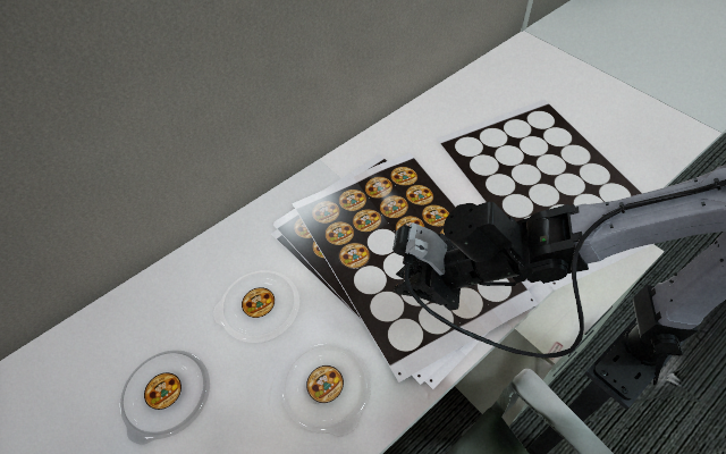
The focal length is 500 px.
Q1. How far off is the grey plastic chair near (484, 438) from whoever took this picture in centimetres? Just the number.
A1. 107.3

Q2. What depth would a depth sensor at the camera report for the clear plastic container lid near (332, 412) in centimetres? Just the number.
A2. 83.3

Q3. Need depth of the black sticker sheets near (306, 246) from the camera. Give it in centimetres. Just the number.
A3. 103.4

Q4. which is deeper the black sticker sheet near (458, 355) or the spot at (346, 77)
A4. spot at (346, 77)

Q5. Please verify whether the lens is less than 31 cm from the spot at (670, 187). True or false?
A5. False

